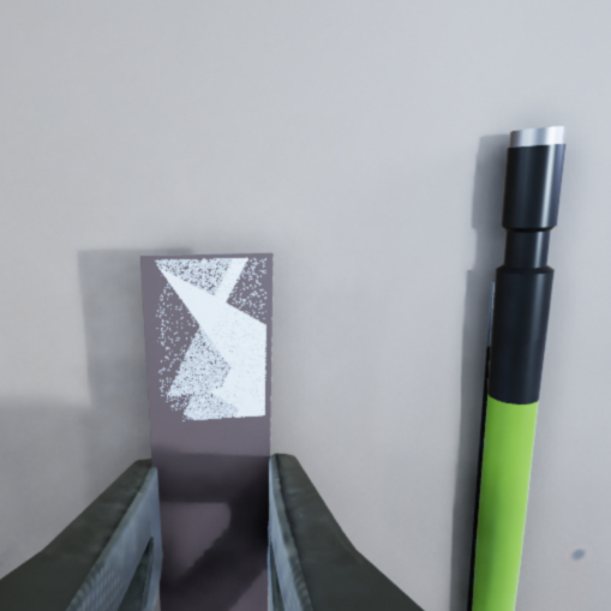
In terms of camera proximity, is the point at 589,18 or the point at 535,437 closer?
the point at 589,18

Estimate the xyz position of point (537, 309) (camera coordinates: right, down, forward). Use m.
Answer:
(0.046, 0.001, 0.110)

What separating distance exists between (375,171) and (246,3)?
3.9cm

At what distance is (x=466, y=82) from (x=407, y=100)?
12 mm

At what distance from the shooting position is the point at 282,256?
10.8cm

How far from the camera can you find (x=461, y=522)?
132 mm

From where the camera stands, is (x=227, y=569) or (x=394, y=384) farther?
(x=394, y=384)

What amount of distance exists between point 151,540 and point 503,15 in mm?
116

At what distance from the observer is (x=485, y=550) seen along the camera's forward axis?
12.6 centimetres

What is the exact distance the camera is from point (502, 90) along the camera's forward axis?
10.9cm

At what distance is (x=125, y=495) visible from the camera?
7.7 cm

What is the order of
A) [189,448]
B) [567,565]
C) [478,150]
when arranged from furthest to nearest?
1. [567,565]
2. [478,150]
3. [189,448]

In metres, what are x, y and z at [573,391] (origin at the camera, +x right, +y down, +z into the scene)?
(0.062, 0.021, 0.129)

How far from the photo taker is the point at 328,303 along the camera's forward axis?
0.112 m

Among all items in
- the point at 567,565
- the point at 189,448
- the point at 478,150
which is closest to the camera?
the point at 189,448

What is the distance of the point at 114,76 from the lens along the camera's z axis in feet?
0.308

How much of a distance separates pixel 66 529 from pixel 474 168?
0.099 meters

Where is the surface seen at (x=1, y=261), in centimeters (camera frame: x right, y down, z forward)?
(-6.0, -0.9, 9.7)

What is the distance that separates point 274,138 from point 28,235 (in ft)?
0.170

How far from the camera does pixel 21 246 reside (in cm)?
9.7

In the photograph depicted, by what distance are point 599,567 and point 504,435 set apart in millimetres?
60

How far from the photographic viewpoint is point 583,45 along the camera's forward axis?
0.110 m

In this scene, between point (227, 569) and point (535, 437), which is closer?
point (227, 569)
